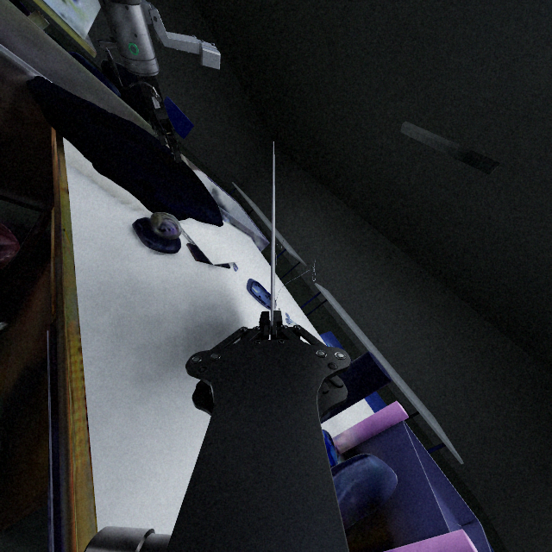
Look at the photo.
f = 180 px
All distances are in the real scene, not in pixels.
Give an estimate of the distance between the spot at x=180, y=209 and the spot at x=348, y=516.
0.772m.
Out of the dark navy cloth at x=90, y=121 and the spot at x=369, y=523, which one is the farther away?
The dark navy cloth at x=90, y=121.
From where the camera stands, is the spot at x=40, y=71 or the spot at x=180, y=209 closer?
The spot at x=180, y=209.
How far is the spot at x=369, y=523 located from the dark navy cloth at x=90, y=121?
1.004m.
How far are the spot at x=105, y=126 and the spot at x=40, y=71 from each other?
0.730m.
